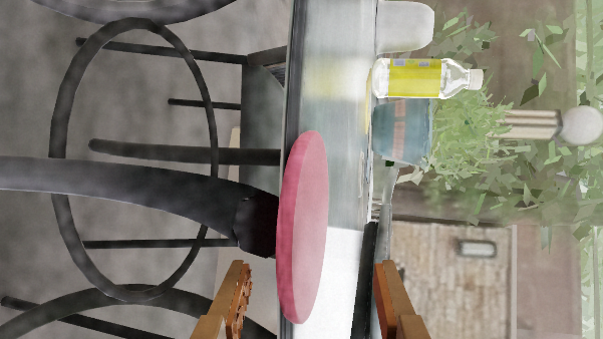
In the direction the fingers point, how far is the surface at (68, 185) ahead of the jaws? In inches, please. Just the number. 9
Relative to the gripper, is the surface at (68, 185) on the left? Return a boolean. True
Say whether I should move up or down, in my camera's view, to point at the red round coaster at (304, 283). down
Does the surface at (292, 142) lie closer than 0.9 inches to the tips of the claw? Return a boolean. False
Checking: how far is the red round coaster at (304, 283) from my camera right now? In inches, please. Just the number. 7
